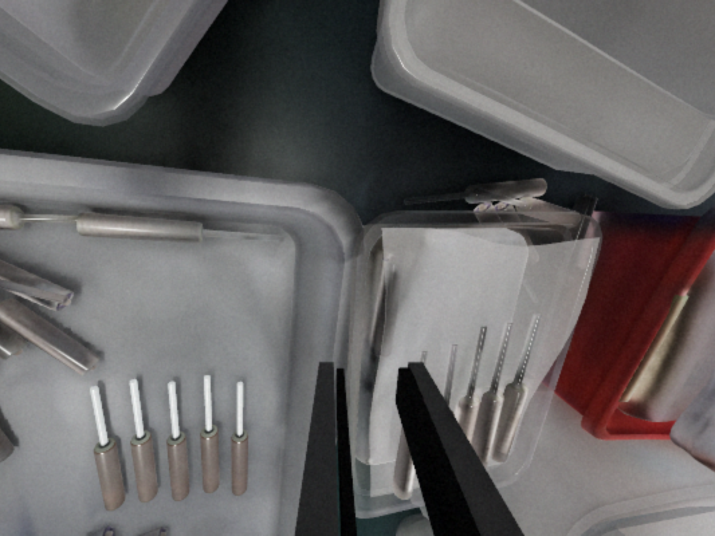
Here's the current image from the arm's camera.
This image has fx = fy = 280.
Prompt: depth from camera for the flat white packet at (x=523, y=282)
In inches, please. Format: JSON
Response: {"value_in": 5.2}

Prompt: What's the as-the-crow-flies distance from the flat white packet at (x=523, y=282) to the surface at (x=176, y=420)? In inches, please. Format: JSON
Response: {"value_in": 7.9}

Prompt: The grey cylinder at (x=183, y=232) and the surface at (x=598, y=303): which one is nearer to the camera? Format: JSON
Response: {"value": "grey cylinder at (x=183, y=232)"}

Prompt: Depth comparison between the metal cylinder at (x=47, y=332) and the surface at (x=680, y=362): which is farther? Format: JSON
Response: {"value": "surface at (x=680, y=362)"}

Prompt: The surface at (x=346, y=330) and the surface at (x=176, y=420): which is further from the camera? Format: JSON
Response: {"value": "surface at (x=176, y=420)"}

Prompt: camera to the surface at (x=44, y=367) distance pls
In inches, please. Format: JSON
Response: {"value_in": 5.2}

